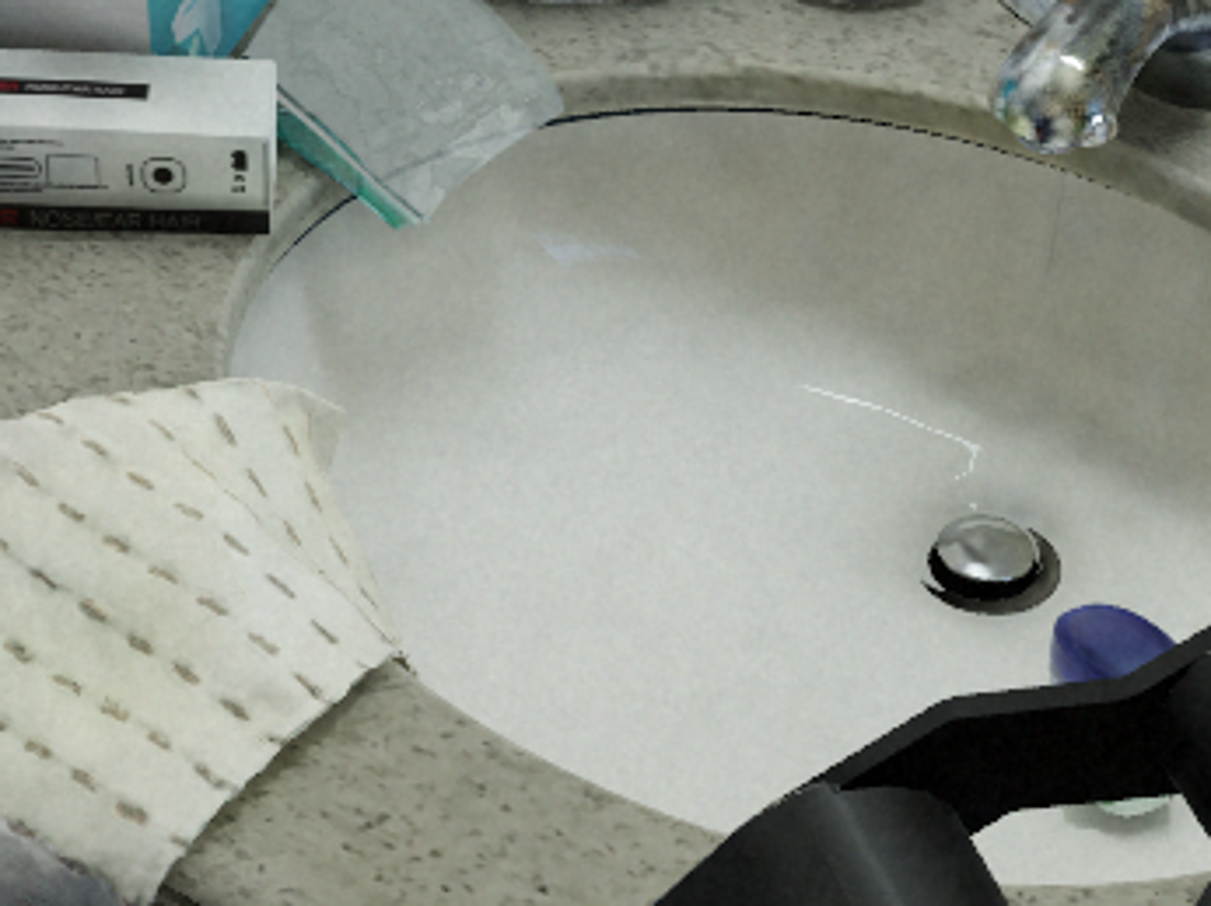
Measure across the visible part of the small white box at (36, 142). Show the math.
Physical span ≈ 6.0 cm
Endpoints: (34, 230), (39, 49)
Span in pixels = √((39 - 34)² + (230 - 49)²) = 181 px
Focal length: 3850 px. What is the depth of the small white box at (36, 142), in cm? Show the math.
Distance from the camera = focal length × physical span / span in pixels = 3850 × 6.0 / 181 = 127.6 cm
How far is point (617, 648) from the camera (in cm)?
132.0
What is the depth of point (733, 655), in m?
1.32
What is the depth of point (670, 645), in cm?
132.4
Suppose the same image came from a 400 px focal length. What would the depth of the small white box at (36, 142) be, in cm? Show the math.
Distance from the camera = focal length × physical span / span in pixels = 400 × 6.0 / 181 = 13.3 cm
